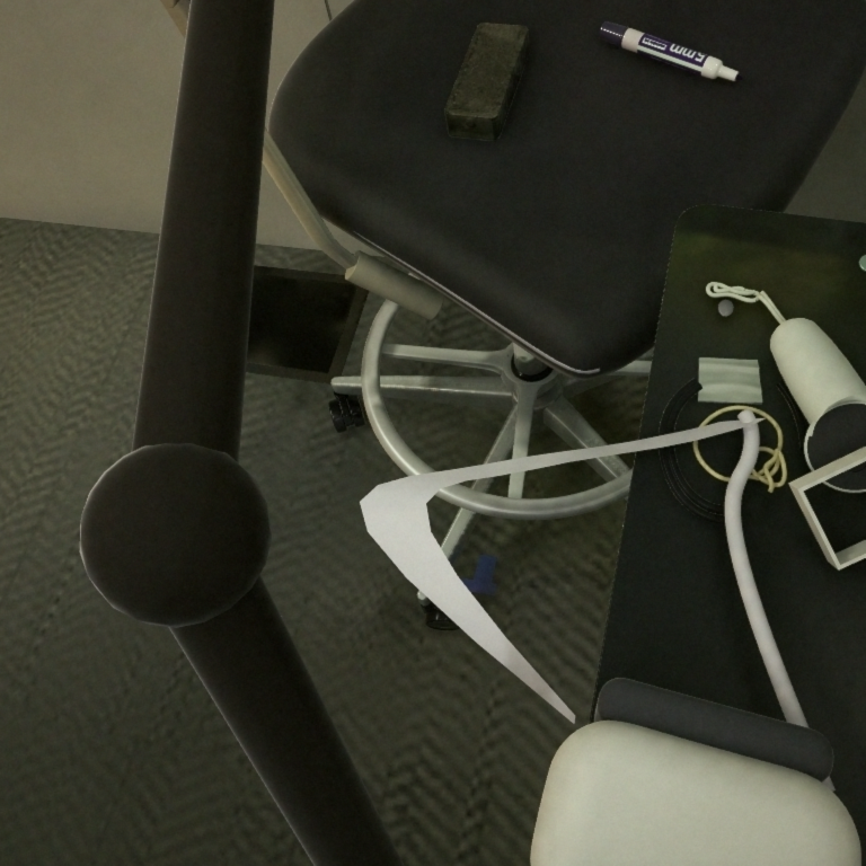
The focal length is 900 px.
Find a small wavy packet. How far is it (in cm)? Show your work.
Pixel: (744, 378)
Edges: (698, 379), (759, 382)
Size in pixels = sqrt((759 - 698)^2 + (382 - 379)^2) = 61 px
Physical size: about 3.9 cm
Depth = focal length * physical size / size in pixels = 900 * 3.9 / 61 = 57.5 cm
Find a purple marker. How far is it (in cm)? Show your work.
Pixel: (699, 59)
Edges: (623, 36), (741, 78)
Size in pixels = sqrt((741 - 623)^2 + (78 - 36)^2) = 125 px
Physical size: about 11.6 cm
Depth = focal length * physical size / size in pixels = 900 * 11.6 / 125 = 83.5 cm
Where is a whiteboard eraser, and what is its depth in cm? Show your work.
Pixel: (500, 47)
Edges: (459, 71), (516, 91)
Size in pixels = sqrt((516 - 459)^2 + (91 - 71)^2) = 60 px
Physical size: about 5.6 cm
Depth = focal length * physical size / size in pixels = 900 * 5.6 / 60 = 84.0 cm
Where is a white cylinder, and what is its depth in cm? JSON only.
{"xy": [834, 399], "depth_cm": 52.5}
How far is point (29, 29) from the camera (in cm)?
145.7
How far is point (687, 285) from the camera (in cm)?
62.5
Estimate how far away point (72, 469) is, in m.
1.617
